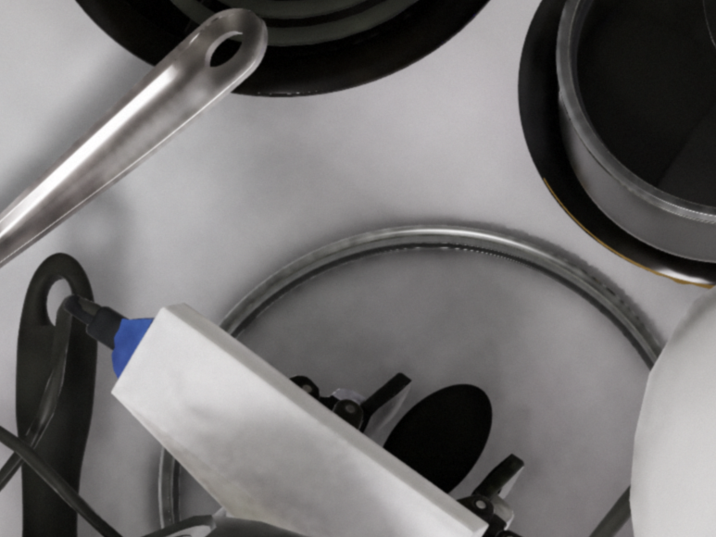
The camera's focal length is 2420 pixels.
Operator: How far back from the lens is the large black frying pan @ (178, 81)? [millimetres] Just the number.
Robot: 980
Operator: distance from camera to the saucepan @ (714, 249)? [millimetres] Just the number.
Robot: 1030
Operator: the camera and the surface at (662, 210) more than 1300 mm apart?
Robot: No.
